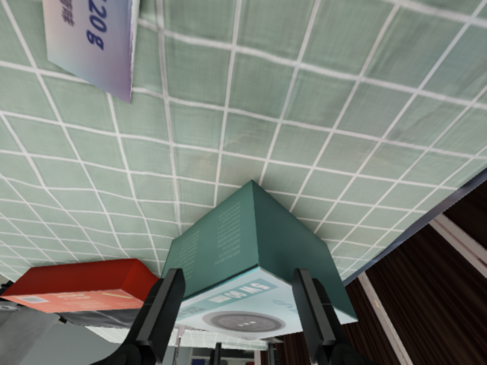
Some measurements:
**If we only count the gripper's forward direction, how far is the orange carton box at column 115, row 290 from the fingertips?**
8.7 centimeters

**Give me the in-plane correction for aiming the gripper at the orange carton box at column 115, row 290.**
18.9 centimeters left; 15.0 centimeters down

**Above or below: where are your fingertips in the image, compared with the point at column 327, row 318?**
above

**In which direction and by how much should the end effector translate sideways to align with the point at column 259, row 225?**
1.7 centimeters right

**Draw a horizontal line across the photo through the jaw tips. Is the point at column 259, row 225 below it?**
no

